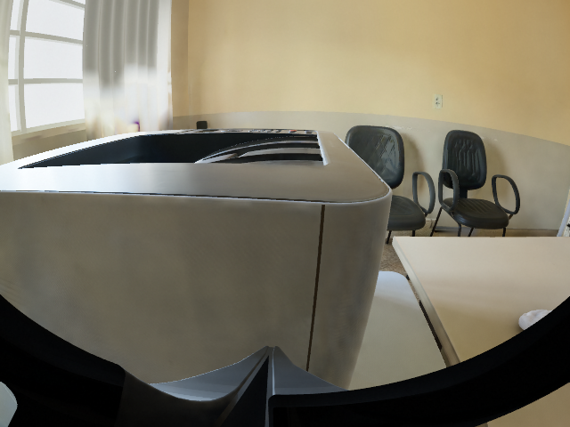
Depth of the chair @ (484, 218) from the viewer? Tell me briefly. The chair @ (484, 218) sits about 155.7 cm away.
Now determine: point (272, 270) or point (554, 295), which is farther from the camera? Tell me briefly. Looks like point (554, 295).
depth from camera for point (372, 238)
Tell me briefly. Somewhere near 10.2 cm.
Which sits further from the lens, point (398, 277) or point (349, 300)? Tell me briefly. Point (398, 277), I'd say.
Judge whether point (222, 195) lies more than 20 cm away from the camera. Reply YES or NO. NO
